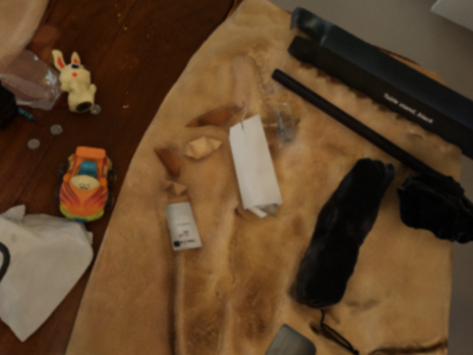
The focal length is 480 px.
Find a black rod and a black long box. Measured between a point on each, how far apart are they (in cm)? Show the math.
Black rod: at (419, 166), depth ≈ 95.7 cm
Black long box: at (387, 80), depth ≈ 98.4 cm
Difference across the image ≈ 18.2 cm
Depth difference = 98.4 − 95.7 = 2.7 cm
Distance = √(difference across the image² + depth difference²) = √(18.2² + 2.7²) = 18.4 cm
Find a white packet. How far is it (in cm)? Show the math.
Pixel: (177, 213)
Edges: (178, 203), (187, 247)
Size in pixels = √((187 − 178)² + (247 − 203)²) = 45 px
Physical size ≈ 8.2 cm
Depth = focal length × physical size / size in pixels = 480 × 8.2 / 45 = 87.5 cm
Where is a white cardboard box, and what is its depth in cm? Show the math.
Pixel: (257, 170)
Edges: (242, 120), (265, 215)
Size in pixels = √((265 − 242)² + (215 − 120)²) = 98 px
Physical size ≈ 17.6 cm
Depth = focal length × physical size / size in pixels = 480 × 17.6 / 98 = 86.2 cm
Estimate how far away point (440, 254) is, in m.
0.901
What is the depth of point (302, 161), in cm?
92.8
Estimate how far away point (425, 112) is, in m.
0.990
